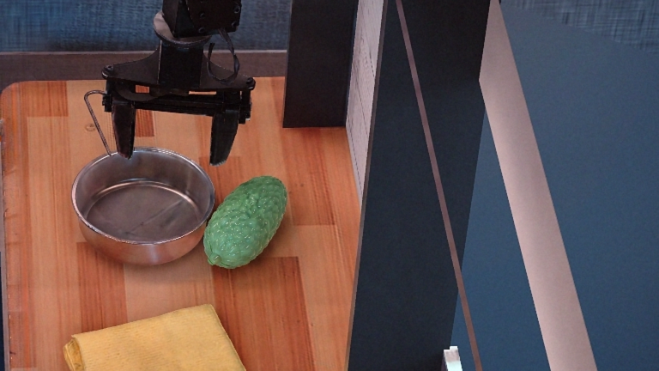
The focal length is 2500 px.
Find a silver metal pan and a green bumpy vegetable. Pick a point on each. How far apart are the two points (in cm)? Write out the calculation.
Silver metal pan: at (142, 202), depth ≈ 173.0 cm
Green bumpy vegetable: at (245, 227), depth ≈ 166.7 cm
Offset in the image plane ≈ 7.6 cm
Depth offset = 173.0 - 166.7 = 6.3 cm
Distance = √(offset in the image plane² + depth offset²) = √(7.6² + 6.3²) = 9.9 cm
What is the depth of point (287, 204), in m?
1.740
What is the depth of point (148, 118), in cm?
179.7
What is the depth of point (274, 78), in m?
1.841
